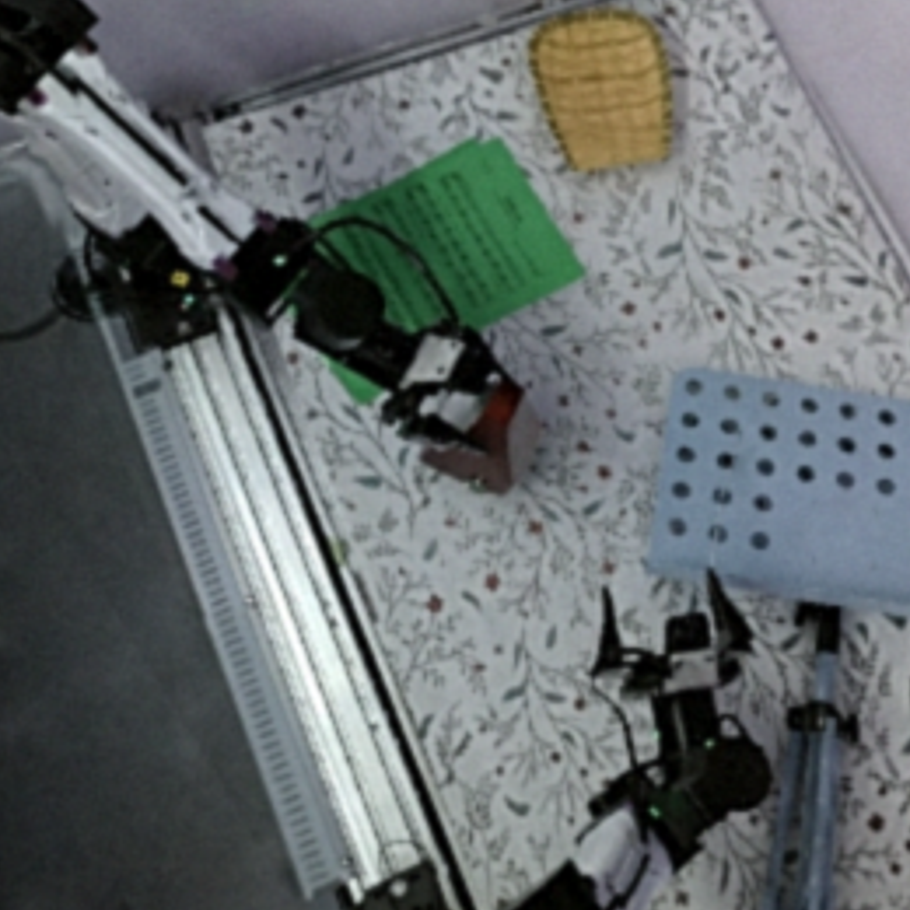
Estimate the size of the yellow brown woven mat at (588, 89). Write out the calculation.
Actual size: about 16.0 cm
Endpoints: (539, 96), (671, 78)
Size in the image = sqrt((671 - 539)^2 + (96 - 78)^2) = 133 px
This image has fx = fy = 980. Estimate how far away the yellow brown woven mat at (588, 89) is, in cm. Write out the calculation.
Depth = focal length * actual size / size in the image = 980 * 16.0 / 133 = 117.9 cm
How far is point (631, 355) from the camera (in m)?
1.11
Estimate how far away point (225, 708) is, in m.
0.97
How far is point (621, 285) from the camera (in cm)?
113.5
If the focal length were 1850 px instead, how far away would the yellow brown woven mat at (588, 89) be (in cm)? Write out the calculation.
Depth = focal length * actual size / size in the image = 1850 * 16.0 / 133 = 222.6 cm
